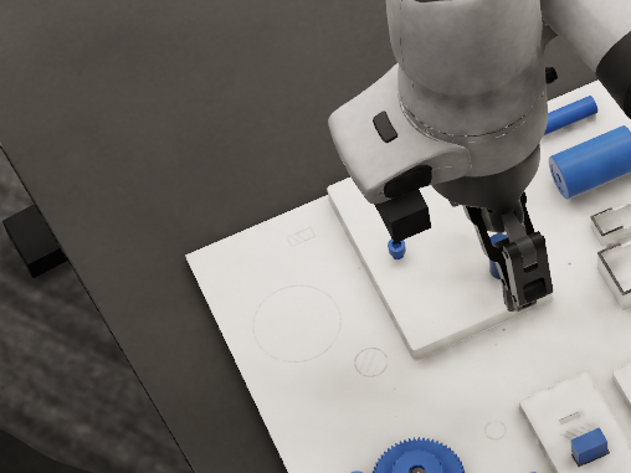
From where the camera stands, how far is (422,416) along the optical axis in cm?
153.2

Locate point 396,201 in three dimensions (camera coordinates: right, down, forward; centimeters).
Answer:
(4.9, -2.1, 137.7)

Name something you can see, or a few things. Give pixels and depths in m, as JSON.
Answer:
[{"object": "large blue cylinder", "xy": [605, 153], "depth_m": 1.590}, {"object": "thin blue rod", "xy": [569, 112], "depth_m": 1.634}]

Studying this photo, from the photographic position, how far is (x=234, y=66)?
171.6cm

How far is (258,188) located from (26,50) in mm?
232

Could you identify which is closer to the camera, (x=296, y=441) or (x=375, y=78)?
(x=296, y=441)

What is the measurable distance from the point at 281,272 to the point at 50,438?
2.857 ft

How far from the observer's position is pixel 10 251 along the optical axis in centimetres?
254.9

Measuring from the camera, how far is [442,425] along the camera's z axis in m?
1.53

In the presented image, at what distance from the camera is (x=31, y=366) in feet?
8.09

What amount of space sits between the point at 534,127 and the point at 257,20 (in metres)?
0.42

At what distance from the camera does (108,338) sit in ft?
8.11

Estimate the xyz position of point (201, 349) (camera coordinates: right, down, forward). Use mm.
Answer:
(-80, 80, 1588)

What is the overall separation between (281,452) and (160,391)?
10.3 centimetres

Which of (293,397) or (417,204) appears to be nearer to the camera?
(417,204)

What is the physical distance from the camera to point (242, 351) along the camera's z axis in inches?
62.01

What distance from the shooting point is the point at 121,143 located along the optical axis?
5.546ft

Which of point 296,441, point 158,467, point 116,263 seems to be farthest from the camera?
point 158,467
